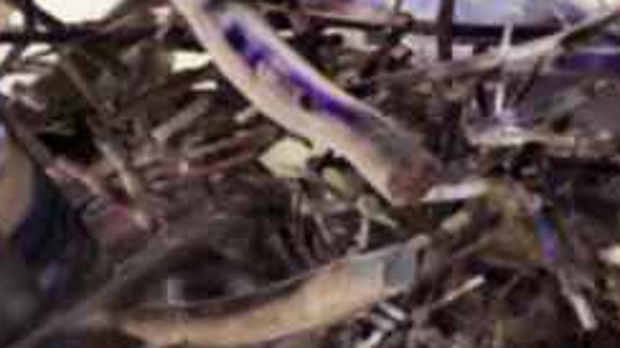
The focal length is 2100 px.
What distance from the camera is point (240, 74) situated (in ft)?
2.160

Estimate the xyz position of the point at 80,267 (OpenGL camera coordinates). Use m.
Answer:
(-0.076, -0.031, -0.697)

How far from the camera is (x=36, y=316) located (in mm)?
691

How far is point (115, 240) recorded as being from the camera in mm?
758

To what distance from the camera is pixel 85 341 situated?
0.665m

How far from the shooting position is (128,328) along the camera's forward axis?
0.663 metres

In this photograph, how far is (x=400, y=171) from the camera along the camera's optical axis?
60.0cm

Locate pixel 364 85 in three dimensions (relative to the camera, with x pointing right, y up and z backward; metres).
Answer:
(0.018, 0.029, -0.692)

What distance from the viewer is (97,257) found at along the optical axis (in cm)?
70.1

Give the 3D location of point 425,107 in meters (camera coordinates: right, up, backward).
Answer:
(0.039, 0.022, -0.709)

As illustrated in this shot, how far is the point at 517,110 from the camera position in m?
0.676

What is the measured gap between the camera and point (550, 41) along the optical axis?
27.33 inches
